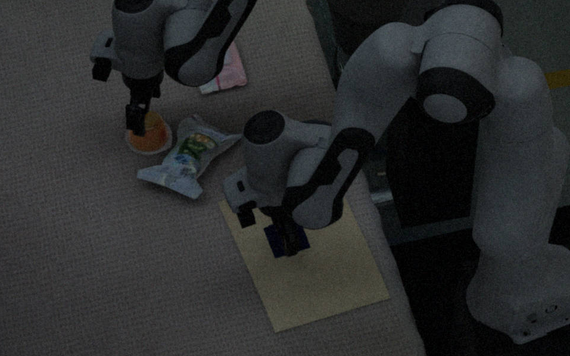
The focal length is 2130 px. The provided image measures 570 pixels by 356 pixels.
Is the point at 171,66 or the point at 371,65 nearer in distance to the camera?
the point at 371,65

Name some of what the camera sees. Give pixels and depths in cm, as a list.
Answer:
- silver snack bag (198, 157): 388.6 cm

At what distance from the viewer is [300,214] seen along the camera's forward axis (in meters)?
3.448

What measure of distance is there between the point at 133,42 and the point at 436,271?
107.5 centimetres

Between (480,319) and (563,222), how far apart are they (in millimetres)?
889

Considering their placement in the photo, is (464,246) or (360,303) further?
(464,246)

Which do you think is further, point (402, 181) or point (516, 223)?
point (402, 181)

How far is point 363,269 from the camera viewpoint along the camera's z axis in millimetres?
3778

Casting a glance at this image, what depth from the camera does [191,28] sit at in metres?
3.627

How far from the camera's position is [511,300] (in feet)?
11.860

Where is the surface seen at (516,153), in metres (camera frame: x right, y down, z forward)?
(0.357, -0.038, 3.287)

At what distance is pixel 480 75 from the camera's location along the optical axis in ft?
10.380

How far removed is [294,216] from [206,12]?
1.412 feet

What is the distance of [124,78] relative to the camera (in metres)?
3.786

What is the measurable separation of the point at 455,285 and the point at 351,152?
3.821 ft

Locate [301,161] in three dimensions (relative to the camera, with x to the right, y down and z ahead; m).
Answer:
(0.026, -0.028, 3.475)

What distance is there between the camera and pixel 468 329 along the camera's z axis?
3753 mm

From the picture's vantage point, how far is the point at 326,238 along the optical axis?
150.28 inches
